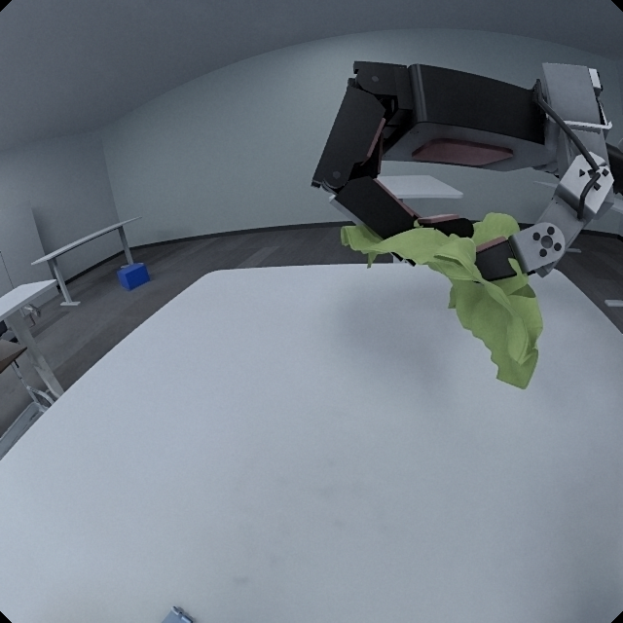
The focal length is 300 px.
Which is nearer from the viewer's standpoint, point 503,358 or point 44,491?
point 503,358

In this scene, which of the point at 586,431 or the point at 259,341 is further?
the point at 259,341

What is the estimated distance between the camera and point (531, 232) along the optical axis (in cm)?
11.0

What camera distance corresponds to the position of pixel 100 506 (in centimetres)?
17.7

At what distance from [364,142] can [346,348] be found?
0.25 metres

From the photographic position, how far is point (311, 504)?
0.18 m

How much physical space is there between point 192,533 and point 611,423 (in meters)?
0.38

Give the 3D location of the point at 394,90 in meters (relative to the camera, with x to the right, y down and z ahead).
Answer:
(0.045, -0.119, 0.125)

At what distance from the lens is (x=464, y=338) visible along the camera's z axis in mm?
332

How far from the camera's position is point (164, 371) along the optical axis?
1.164ft

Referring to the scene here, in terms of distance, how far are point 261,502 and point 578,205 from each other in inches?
10.59

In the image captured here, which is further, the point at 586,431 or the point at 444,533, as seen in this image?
the point at 586,431

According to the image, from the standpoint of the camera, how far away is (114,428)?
265mm

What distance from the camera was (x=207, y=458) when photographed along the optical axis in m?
0.23

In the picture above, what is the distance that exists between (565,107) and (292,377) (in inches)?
13.04

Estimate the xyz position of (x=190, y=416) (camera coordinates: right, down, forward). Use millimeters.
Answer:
(-126, 109, 279)

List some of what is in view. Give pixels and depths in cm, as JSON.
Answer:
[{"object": "green cloth", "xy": [519, 333], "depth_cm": 11.6}]

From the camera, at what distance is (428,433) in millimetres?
225
